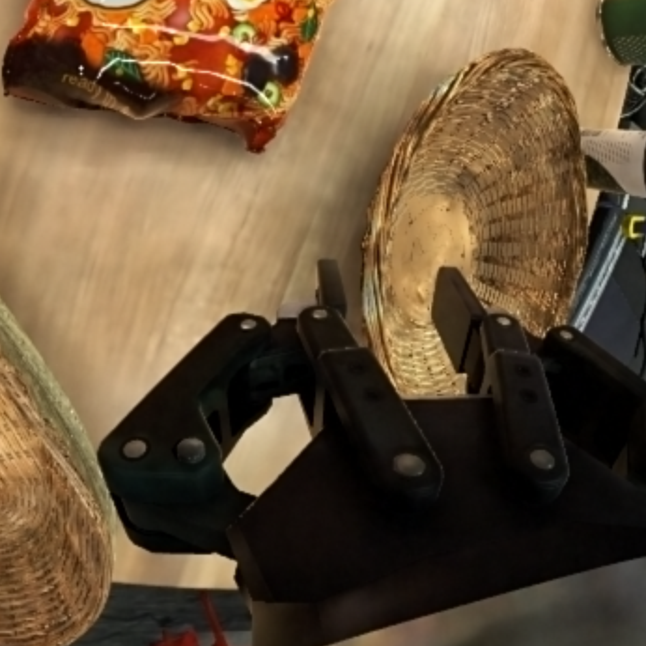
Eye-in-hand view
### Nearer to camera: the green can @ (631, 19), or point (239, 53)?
That's point (239, 53).

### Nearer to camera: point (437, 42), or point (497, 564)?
That's point (497, 564).

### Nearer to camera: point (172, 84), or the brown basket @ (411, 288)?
That's point (172, 84).

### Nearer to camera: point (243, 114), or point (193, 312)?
That's point (243, 114).

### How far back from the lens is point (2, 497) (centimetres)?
Approximately 19.1 centimeters.

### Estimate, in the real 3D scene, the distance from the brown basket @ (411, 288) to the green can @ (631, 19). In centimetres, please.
Approximately 29.2 centimeters.

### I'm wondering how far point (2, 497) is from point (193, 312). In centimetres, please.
Estimated: 14.0 centimeters.

